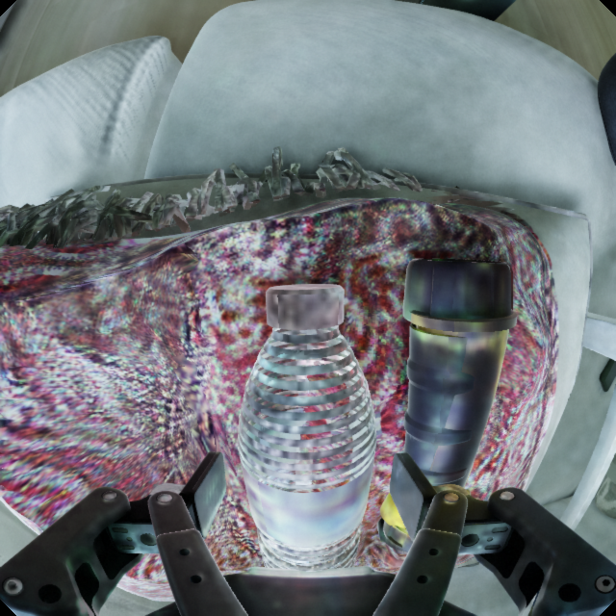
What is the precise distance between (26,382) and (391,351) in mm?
161

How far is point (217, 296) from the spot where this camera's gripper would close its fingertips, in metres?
0.09

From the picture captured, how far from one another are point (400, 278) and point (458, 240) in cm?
3.7

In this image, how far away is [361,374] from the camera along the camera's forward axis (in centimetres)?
11.0

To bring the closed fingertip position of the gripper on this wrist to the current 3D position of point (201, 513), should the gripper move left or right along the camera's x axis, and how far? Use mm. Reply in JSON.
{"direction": "left", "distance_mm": 38}

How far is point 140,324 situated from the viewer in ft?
0.33

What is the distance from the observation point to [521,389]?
130mm

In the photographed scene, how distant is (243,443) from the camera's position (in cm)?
10.4

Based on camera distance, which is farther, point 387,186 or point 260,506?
point 387,186

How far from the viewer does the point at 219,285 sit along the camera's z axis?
125 mm

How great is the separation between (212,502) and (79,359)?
0.244ft

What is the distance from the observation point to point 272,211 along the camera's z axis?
6.14 inches

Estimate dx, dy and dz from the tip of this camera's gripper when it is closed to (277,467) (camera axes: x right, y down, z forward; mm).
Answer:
(-11, -18, -32)

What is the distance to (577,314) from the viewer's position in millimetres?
143

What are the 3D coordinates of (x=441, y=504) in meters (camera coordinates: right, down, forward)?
(0.040, 0.059, 0.067)

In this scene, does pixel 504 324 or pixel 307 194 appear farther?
pixel 307 194

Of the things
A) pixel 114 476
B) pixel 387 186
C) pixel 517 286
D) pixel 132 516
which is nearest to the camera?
pixel 132 516

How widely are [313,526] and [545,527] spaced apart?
0.09m

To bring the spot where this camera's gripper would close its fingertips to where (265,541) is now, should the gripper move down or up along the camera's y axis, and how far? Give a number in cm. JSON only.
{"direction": "down", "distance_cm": 4.9}

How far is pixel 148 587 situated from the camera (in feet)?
0.38

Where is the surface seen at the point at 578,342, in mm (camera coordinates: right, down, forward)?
(200, 25, 149)

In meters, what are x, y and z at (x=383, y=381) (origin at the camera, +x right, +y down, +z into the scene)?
(0.039, 0.038, 0.144)

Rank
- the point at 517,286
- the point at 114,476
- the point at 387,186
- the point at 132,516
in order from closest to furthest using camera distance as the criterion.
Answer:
the point at 132,516 → the point at 114,476 → the point at 517,286 → the point at 387,186

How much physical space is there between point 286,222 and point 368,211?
0.04 metres

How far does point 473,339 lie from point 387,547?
0.20 meters

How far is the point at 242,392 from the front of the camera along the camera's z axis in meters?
0.15

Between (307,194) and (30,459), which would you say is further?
(307,194)
